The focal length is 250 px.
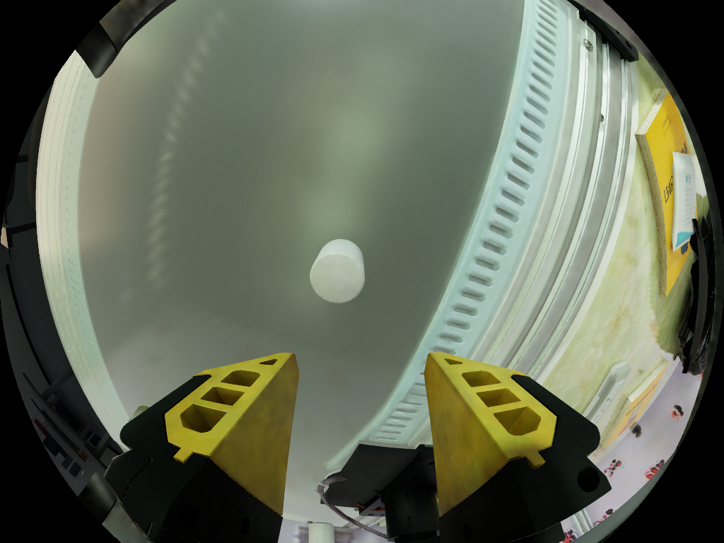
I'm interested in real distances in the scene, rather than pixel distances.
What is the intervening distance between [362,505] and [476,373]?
0.322 m

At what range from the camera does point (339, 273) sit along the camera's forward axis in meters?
0.106

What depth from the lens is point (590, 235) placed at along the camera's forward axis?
0.130 metres

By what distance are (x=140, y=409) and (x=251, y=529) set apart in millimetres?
293

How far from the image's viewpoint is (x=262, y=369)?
0.241ft

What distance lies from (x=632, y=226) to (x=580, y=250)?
8.2 cm

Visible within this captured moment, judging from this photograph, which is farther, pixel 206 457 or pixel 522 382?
pixel 522 382

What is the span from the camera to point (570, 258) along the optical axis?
142mm

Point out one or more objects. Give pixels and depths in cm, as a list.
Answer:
- small white cylinder [346, 282]: 10.8 cm
- long translucent case [617, 371]: 16.9 cm

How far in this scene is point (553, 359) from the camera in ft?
0.567

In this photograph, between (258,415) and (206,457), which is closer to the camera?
(206,457)

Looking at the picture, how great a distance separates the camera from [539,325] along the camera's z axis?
0.156m

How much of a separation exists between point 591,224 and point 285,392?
217 mm

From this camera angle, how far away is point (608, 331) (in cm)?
16.1

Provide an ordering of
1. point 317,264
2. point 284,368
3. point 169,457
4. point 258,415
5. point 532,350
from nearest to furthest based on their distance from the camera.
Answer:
1. point 169,457
2. point 258,415
3. point 284,368
4. point 317,264
5. point 532,350

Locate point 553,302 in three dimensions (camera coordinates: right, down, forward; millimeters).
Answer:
(144, 23, 148)

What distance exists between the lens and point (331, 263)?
0.343ft

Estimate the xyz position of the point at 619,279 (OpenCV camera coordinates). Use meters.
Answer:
(0.234, 0.007, 0.141)
